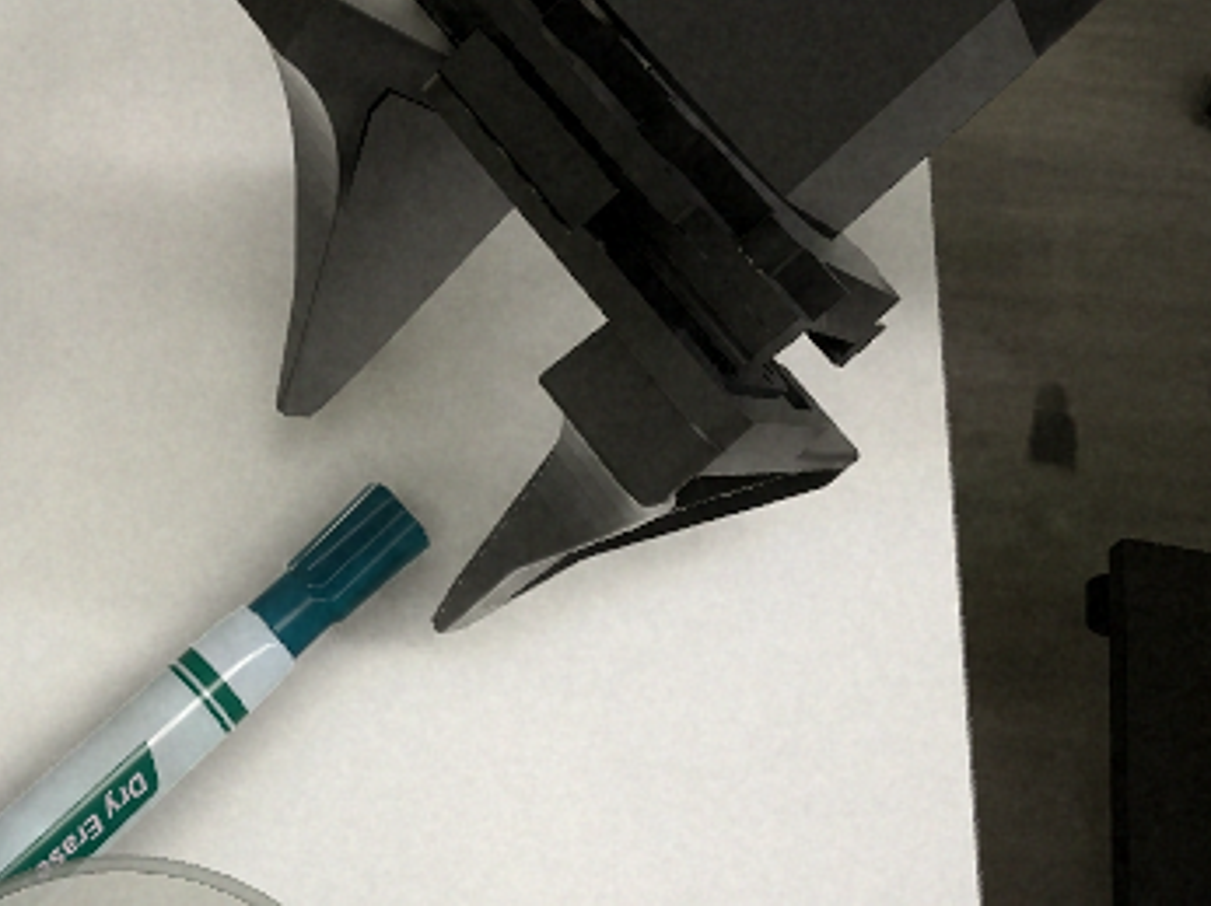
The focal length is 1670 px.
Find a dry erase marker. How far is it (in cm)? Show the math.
Position in the image: (110, 799)
Edge pixels: (70, 752), (132, 822)
Apparent span = sqrt((132 - 70)^2 + (822 - 752)^2) = 94 px
Physical span: about 1.7 cm
Distance from the camera = focal length * physical span / apparent span = 1670 * 1.7 / 94 = 30.2 cm
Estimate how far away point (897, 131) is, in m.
0.151
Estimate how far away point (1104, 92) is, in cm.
142.0
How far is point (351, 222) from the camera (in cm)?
27.4
